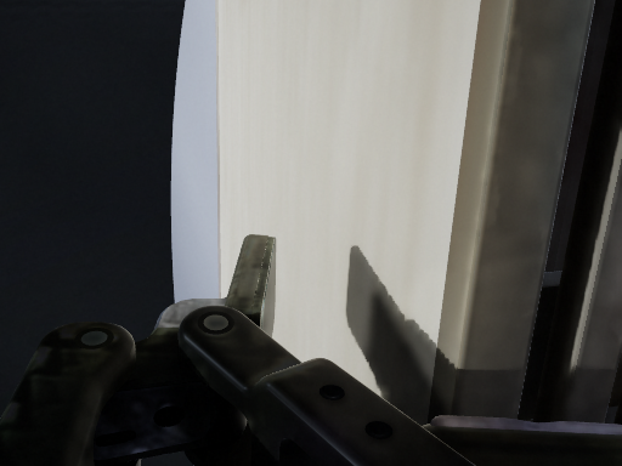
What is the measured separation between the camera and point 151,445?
0.112 meters

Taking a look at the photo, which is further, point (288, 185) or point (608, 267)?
point (288, 185)

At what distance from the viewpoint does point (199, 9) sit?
0.542 metres

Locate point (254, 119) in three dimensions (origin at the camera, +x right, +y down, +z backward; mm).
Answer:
(-22, -45, -273)

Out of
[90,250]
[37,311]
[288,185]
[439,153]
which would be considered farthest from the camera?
[90,250]

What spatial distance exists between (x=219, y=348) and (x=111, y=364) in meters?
0.016

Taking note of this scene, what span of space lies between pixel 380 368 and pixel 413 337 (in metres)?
0.022

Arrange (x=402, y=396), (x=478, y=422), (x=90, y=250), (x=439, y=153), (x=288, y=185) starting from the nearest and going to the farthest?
(x=478, y=422), (x=439, y=153), (x=402, y=396), (x=288, y=185), (x=90, y=250)

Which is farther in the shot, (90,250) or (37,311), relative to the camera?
(90,250)

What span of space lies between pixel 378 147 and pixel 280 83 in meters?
0.091

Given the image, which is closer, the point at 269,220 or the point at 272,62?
the point at 272,62

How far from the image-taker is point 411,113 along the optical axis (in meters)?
0.128

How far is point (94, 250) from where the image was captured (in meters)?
1.295

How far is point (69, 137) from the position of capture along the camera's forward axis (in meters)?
1.555

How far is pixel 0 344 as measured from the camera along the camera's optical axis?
3.598ft

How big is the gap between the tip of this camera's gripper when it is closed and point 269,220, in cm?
10.2

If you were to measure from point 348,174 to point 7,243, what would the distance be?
1.241 metres

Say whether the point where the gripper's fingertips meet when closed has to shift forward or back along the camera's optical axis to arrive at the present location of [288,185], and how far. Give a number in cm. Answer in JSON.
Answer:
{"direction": "forward", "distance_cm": 5.5}

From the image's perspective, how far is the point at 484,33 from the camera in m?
0.101

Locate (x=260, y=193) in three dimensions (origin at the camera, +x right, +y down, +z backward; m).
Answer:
(-0.020, -0.016, -0.271)

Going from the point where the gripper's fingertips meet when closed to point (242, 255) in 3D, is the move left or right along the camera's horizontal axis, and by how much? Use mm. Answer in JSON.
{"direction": "left", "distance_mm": 48}

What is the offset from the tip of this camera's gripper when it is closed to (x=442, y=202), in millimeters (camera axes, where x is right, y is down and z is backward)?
(-11, -11, 52)

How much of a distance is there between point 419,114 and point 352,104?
37 millimetres

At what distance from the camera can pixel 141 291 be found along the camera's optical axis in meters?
1.237

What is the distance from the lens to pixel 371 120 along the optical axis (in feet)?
0.487

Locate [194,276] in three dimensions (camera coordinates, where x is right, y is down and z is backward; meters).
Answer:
(-0.112, 0.042, -0.663)
